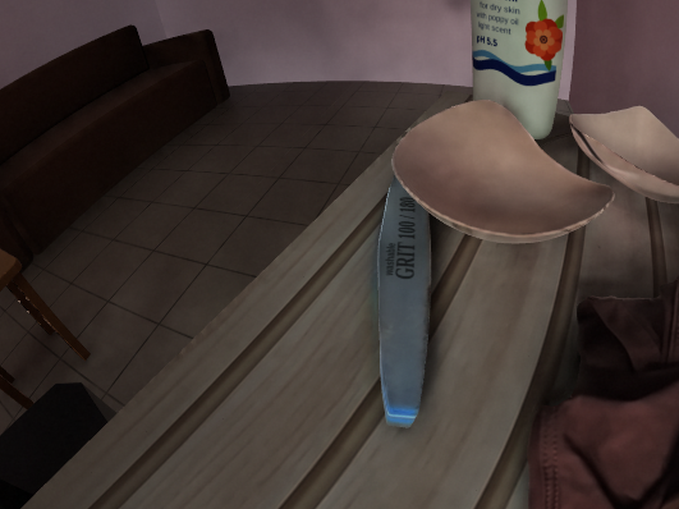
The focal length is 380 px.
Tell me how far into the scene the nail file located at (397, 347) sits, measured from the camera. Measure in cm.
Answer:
13.9 cm
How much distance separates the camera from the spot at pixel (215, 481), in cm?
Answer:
11.5 cm
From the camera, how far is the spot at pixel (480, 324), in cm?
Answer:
15.6 cm
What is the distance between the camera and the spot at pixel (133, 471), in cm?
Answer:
11.6 cm
